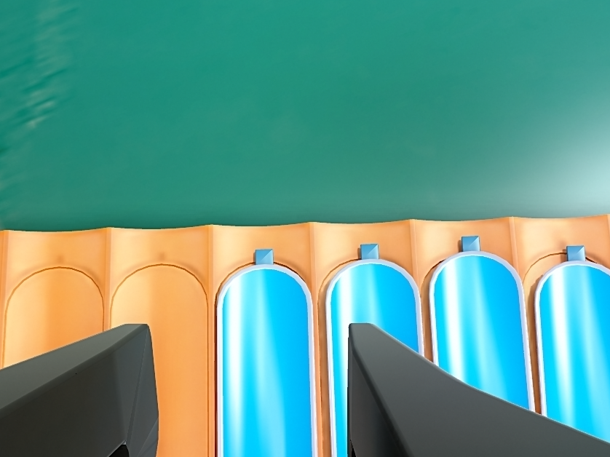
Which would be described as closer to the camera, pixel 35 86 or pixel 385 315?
pixel 385 315

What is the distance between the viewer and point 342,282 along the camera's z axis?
0.468ft

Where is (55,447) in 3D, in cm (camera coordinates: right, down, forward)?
(-1.8, 1.6, 6.9)

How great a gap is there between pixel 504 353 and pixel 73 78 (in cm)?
8.9

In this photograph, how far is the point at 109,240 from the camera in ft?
0.47

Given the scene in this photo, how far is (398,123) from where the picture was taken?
16.6 cm

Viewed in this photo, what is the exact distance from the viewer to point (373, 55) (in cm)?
17.0

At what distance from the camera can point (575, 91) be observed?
16.8 cm

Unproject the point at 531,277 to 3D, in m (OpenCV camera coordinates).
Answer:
(0.035, 0.008, 0.144)

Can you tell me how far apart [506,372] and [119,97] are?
0.08 metres

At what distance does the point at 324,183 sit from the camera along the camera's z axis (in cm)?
16.3

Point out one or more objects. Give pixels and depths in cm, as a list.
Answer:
- blue strip (262, 377): 13.9 cm

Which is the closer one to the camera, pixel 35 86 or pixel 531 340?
pixel 531 340

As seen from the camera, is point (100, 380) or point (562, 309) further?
point (562, 309)

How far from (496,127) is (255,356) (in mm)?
62

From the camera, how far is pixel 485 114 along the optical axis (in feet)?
0.55

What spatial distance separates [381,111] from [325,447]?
0.06 metres

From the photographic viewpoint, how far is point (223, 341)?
0.456 feet
